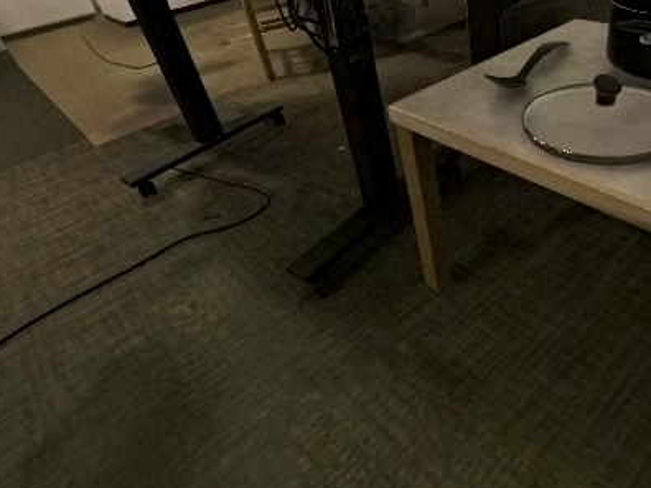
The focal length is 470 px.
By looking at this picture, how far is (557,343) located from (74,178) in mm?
1766

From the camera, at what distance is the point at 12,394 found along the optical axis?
117.5cm

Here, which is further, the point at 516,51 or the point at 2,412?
the point at 2,412

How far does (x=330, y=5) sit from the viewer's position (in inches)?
30.52

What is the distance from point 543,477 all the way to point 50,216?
65.11 inches

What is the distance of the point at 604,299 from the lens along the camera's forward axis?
2.897 ft

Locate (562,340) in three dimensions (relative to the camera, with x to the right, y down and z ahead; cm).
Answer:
(46.8, 19.1, 84.5)

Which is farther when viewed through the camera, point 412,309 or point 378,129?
point 378,129

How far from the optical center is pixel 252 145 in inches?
72.88

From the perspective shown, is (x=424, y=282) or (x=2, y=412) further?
(x=2, y=412)

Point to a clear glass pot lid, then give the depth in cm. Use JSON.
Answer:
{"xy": [615, 127], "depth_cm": 52.7}

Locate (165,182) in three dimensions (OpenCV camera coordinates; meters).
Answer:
(-0.497, -0.215, 1.778)

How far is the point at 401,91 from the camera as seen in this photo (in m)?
1.95

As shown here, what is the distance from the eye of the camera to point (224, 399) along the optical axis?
3.262 ft

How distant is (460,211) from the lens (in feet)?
4.04

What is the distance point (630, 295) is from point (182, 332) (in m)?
0.98

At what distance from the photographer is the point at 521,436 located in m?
0.74

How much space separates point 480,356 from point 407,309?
0.20 m
